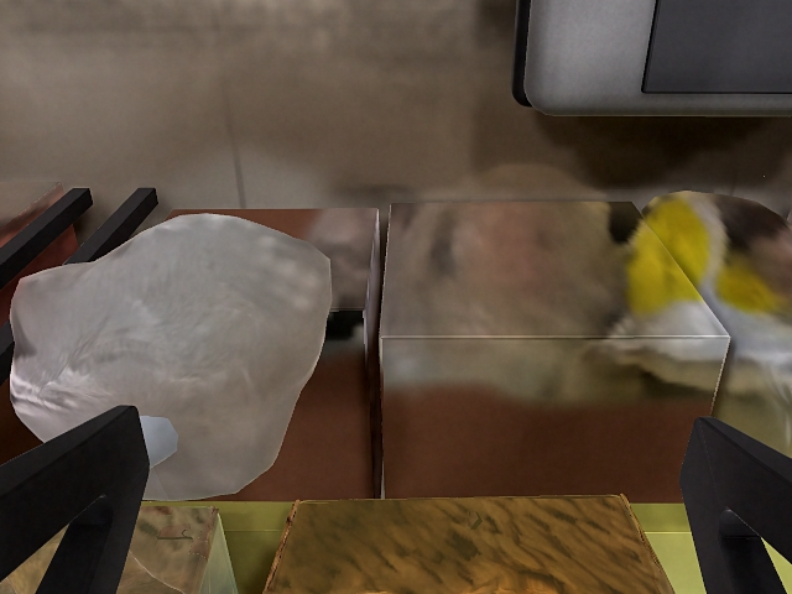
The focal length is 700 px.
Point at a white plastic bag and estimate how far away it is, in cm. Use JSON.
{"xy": [155, 331], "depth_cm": 61.7}
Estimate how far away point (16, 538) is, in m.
0.08
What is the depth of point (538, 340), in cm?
79.6
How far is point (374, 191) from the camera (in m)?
1.15
